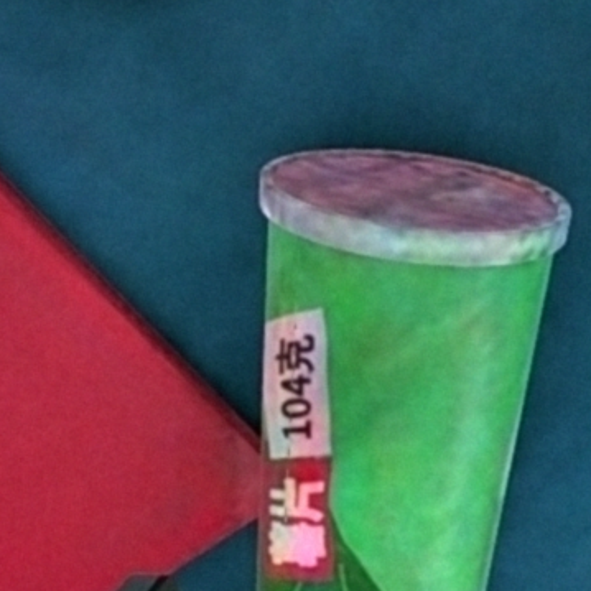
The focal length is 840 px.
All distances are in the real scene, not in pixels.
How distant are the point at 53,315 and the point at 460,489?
0.389ft

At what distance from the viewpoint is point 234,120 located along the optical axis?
228 millimetres

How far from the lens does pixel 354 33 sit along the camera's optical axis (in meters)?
0.220

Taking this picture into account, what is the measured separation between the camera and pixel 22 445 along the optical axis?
0.822 ft

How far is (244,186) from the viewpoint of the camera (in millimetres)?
234

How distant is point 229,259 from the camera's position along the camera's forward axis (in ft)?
0.791

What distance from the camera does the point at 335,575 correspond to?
20.0 cm

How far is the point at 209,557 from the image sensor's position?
0.278m

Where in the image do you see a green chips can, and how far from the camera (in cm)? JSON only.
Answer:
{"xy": [377, 493], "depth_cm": 18.8}

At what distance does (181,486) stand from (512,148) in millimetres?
138

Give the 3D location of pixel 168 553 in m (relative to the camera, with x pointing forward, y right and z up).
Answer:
(0.265, -0.040, -0.082)

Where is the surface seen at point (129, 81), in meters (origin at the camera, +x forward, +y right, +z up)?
(0.225, -0.040, 0.052)

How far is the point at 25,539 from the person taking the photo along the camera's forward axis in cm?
26.3
